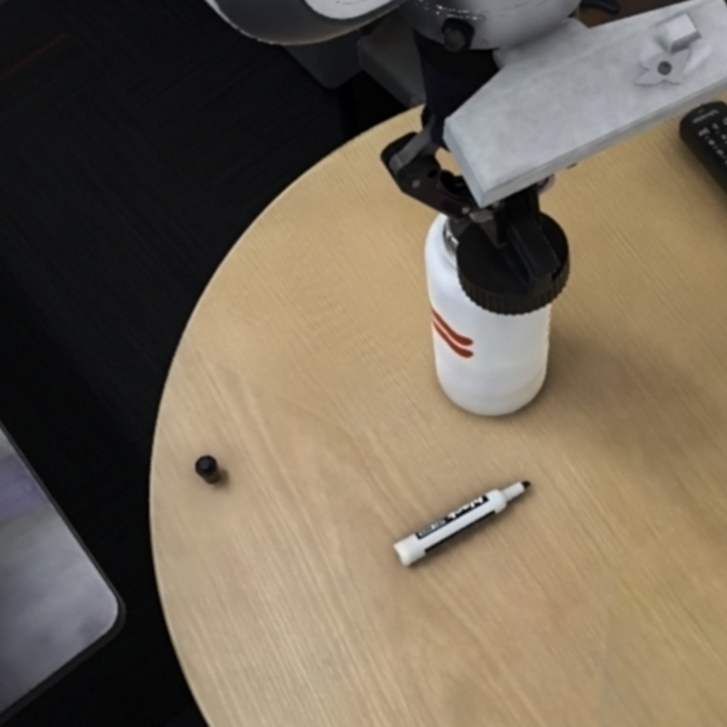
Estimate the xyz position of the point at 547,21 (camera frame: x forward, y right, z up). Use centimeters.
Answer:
(50.0, 7.9, 14.7)

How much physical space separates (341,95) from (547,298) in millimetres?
1077

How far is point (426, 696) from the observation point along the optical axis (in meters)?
0.87

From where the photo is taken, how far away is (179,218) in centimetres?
190.5

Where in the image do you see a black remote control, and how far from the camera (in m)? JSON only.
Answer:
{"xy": [708, 132], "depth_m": 1.022}

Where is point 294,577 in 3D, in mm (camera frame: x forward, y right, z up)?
(921, -53, -166)

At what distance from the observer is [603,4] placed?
0.75 metres

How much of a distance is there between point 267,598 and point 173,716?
733 millimetres

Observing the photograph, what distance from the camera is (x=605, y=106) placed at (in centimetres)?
48.3

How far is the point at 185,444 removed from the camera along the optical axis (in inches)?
38.49

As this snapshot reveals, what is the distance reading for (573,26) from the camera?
505 mm

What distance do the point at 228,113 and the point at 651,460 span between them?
125.4 cm

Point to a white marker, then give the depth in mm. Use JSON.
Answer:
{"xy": [467, 520], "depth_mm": 909}

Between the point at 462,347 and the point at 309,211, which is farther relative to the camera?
the point at 309,211

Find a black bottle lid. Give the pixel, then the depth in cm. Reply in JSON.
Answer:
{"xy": [526, 286], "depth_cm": 68.9}

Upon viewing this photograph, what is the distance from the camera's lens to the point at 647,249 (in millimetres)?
1011

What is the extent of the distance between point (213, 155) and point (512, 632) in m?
1.25

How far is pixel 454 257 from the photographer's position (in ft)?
2.55

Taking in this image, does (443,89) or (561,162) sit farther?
(443,89)

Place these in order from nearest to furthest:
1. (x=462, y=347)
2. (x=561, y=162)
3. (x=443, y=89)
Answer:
(x=561, y=162)
(x=443, y=89)
(x=462, y=347)
